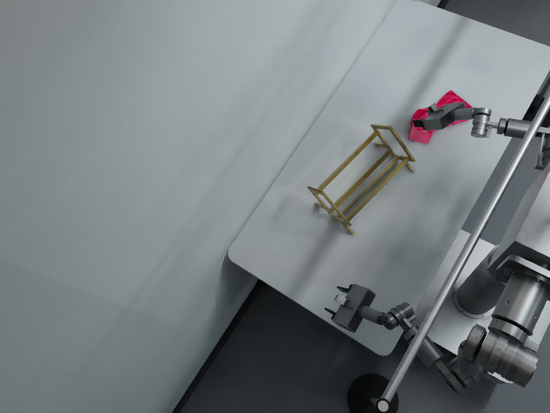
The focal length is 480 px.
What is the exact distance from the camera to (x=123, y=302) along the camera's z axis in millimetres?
1593

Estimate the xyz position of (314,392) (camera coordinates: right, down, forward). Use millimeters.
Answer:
(207, 984, 2544)

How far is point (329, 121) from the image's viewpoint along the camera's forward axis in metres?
2.272

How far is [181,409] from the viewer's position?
8.603 feet

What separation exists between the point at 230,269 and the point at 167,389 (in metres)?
0.671

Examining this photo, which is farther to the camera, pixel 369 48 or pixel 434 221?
pixel 369 48

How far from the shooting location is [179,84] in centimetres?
129.9

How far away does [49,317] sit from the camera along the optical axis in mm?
1302

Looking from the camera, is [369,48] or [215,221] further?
[369,48]

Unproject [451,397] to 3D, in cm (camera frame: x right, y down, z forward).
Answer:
(89.1, 96.3, 242.5)

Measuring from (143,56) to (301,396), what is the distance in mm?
2013

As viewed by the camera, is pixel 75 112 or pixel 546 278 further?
pixel 546 278

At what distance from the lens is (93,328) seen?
4.964 feet

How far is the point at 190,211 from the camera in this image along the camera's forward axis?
168.9cm

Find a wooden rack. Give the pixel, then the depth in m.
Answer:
[384,181], 2.016 m

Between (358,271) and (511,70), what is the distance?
1177mm

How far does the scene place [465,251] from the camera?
1192 millimetres

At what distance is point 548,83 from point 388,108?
1.043 metres
